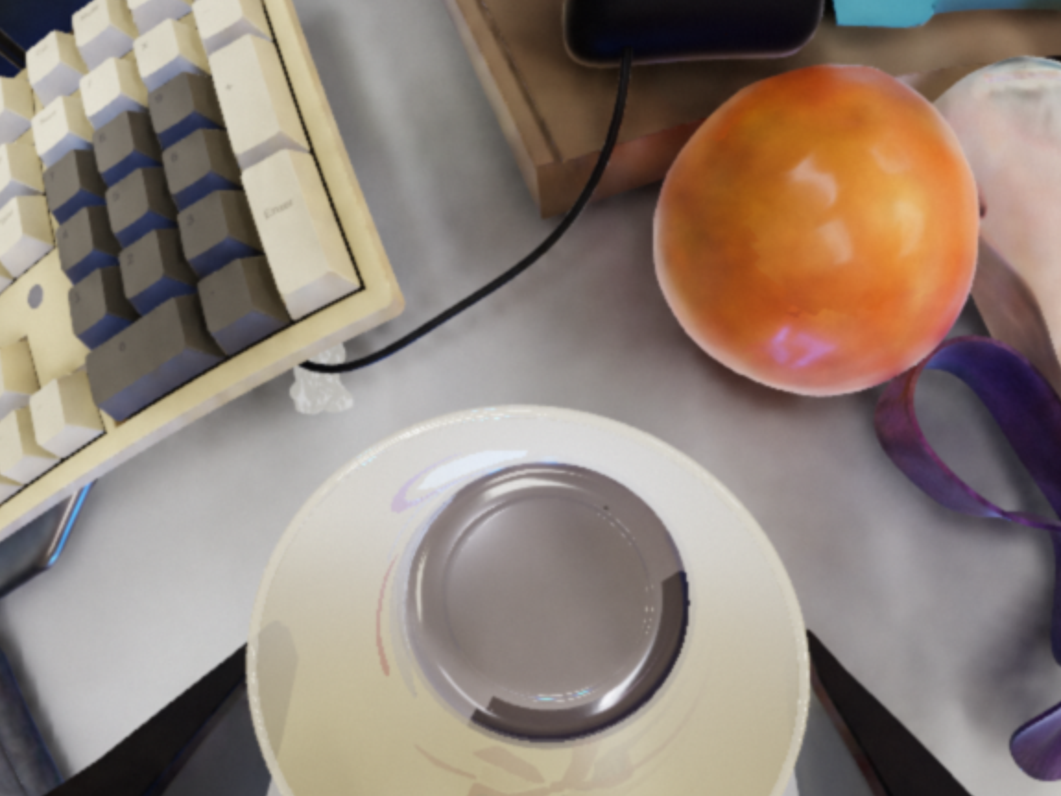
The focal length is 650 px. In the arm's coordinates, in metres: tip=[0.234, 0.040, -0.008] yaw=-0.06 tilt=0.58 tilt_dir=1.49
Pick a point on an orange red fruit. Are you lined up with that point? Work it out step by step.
Orange red fruit: at (781, 180)
Where the gripper would land: (547, 607)
Gap right in the image: about 0.041 m
Gap up in the image: about 0.084 m
Image right, in the arm's axes = (cos(yaw), sin(yaw)) = (cos(-0.06), sin(-0.06)) = (0.998, -0.060)
Image up, in the arm's axes = (-sin(yaw), cos(yaw)) = (0.060, 0.998)
Move = gap right * image right + gap up * image up = 0.041 * (0.998, -0.060) + 0.084 * (0.060, 0.998) = (0.046, 0.081) m
New position = tip + move = (0.234, 0.040) + (0.046, 0.081) = (0.280, 0.121) m
Distance to move = sqrt(0.046^2 + 0.081^2) = 0.093 m
Lined up (within 0.02 m)? 0.093 >= 0.02, so no
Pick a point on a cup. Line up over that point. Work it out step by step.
Cup: at (584, 765)
Where the gripper would land: (547, 607)
Gap right in the image: about 0.010 m
Gap up in the image: about -0.033 m
Image right, in the arm's axes = (cos(yaw), sin(yaw)) = (cos(-0.06), sin(-0.06)) = (0.998, -0.060)
Image up, in the arm's axes = (-sin(yaw), cos(yaw)) = (0.060, 0.998)
Move = gap right * image right + gap up * image up = 0.010 * (0.998, -0.060) + (-0.033) * (0.060, 0.998) = (0.008, -0.034) m
New position = tip + move = (0.234, 0.040) + (0.008, -0.034) = (0.242, 0.006) m
Distance to move = sqrt(0.008^2 + (-0.034)^2) = 0.035 m
Already lined up (within 0.02 m)? 0.035 >= 0.02, so no
